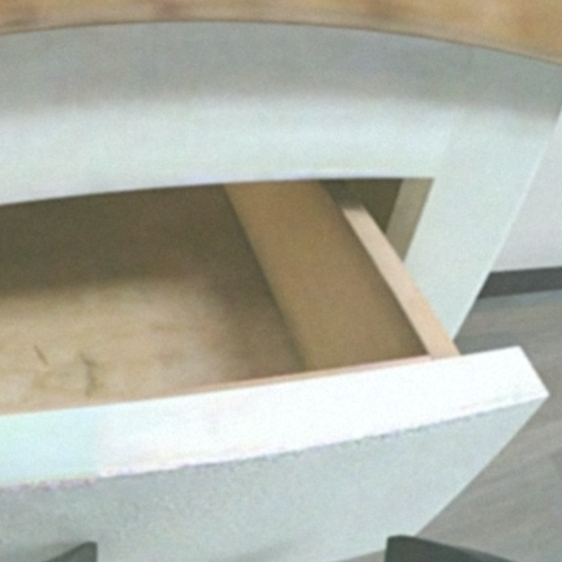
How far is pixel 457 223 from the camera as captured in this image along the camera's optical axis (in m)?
0.231

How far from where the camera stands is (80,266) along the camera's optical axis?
0.303 metres

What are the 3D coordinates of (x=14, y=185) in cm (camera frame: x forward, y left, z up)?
(15.1, 8.0, 3.1)

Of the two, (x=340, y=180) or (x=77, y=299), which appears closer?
(x=340, y=180)

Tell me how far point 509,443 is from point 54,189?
1.228 m

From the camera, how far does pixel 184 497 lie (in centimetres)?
12.6

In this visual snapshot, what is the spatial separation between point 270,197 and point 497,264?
49.87 inches

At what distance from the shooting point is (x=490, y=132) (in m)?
0.201

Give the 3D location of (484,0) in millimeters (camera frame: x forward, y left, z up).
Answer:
(135, -61, 78)

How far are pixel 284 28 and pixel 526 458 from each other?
1.227 m

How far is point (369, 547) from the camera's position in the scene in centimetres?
21.6

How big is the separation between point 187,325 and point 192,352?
1.9cm

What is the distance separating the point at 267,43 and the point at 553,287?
1698 millimetres

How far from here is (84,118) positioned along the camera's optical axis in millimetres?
146

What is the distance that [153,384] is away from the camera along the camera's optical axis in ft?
0.831

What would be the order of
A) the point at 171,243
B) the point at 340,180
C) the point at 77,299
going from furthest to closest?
the point at 171,243 > the point at 77,299 > the point at 340,180

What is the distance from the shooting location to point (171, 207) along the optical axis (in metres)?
0.359

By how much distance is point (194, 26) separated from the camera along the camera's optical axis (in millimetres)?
139

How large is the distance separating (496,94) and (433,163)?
1.45 inches

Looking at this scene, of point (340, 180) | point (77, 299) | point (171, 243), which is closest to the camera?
point (340, 180)

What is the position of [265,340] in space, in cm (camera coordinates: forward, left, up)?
(28.8, 0.8, -3.2)
